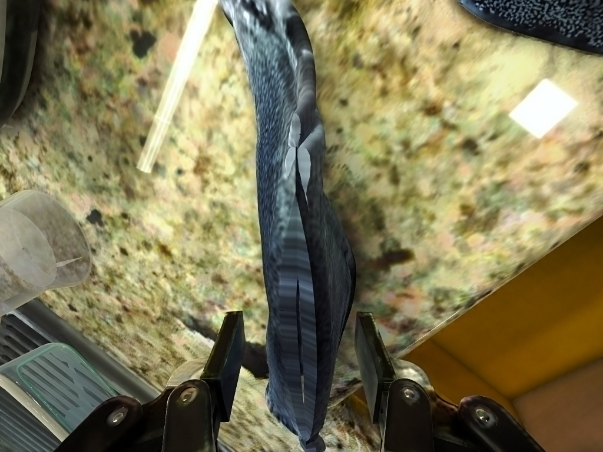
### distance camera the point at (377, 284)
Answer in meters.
Approx. 0.165 m.

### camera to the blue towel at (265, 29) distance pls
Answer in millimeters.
Approx. 106 mm.

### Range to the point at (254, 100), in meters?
Approx. 0.127 m.

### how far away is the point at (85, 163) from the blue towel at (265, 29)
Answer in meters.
Approx. 0.173 m.

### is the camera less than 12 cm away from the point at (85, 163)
No.

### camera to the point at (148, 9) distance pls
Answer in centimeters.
Approx. 14.6 cm.

